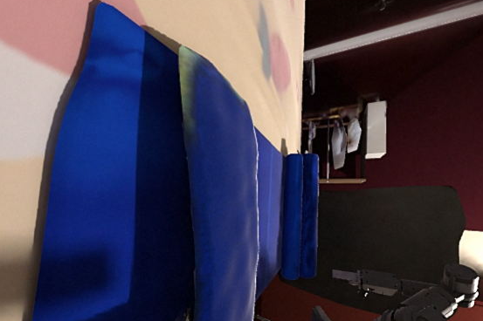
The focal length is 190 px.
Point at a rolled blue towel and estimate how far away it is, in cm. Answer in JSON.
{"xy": [292, 267], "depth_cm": 47.3}
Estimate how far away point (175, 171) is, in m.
0.158
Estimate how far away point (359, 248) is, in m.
0.810
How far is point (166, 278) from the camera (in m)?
0.151
